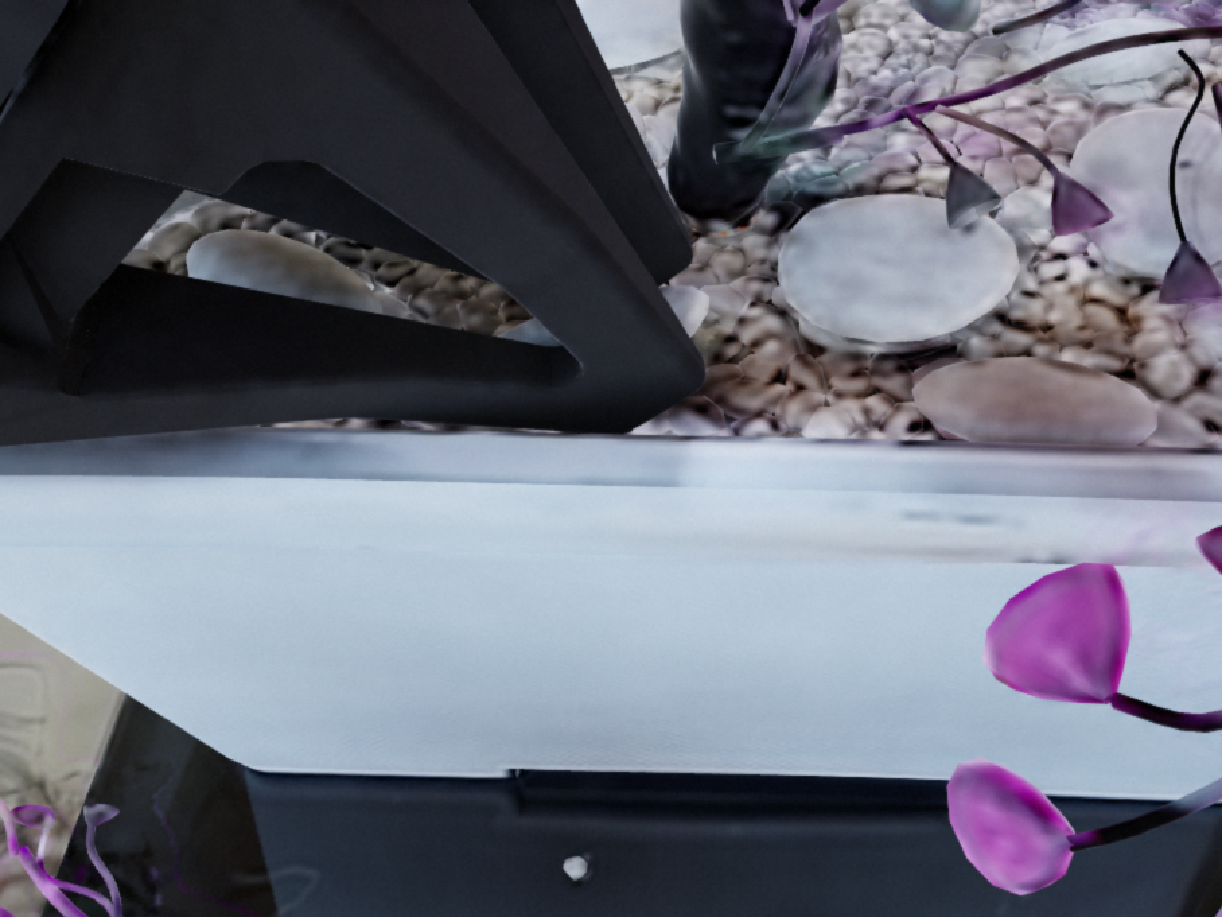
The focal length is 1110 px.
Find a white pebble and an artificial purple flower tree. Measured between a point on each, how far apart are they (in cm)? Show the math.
White pebble: pixel (909, 247), depth ≈ 14.1 cm
Artificial purple flower tree: pixel (770, 54), depth ≈ 12.9 cm
Offset in the image plane ≈ 2.7 cm
Depth offset = 14.1 - 12.9 = 1.2 cm
Distance = sqrt(offset in the image plane^2 + depth offset^2) = sqrt(2.7^2 + 1.2^2) = 3.0 cm
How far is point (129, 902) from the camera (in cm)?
21.0
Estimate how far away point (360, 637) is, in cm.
16.0
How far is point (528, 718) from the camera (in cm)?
18.9
